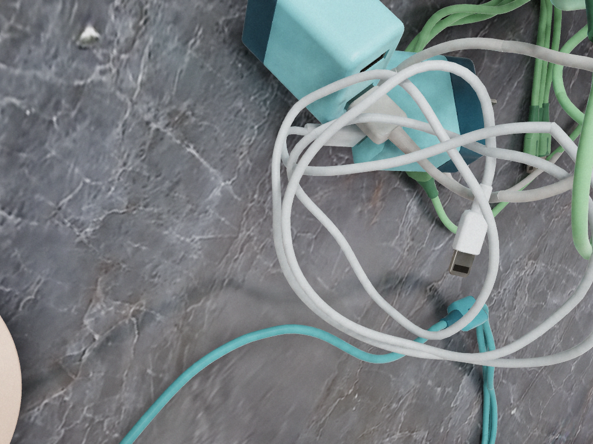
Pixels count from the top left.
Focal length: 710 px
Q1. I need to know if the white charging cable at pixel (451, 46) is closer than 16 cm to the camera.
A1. no

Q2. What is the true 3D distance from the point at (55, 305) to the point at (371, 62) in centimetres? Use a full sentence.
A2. A string stretched from the point at (55, 305) to the point at (371, 62) would measure 13.7 cm.

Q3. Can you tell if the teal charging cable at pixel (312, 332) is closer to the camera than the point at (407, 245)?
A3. yes

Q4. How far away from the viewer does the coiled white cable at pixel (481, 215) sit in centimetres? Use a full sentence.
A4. The distance between the lens and the coiled white cable at pixel (481, 215) is 20.1 cm.

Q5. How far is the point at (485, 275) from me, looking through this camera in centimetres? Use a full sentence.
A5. The z-distance from the camera to the point at (485, 275) is 39.4 cm.

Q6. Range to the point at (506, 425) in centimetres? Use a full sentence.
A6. The point at (506, 425) appears at a camera distance of 44.5 cm.

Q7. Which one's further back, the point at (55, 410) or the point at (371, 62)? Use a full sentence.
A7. Comparing the point at (55, 410) with the point at (371, 62), the object at greater depth is the point at (55, 410).

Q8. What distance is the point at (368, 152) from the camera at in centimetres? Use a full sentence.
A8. The z-distance from the camera to the point at (368, 152) is 25.8 cm.

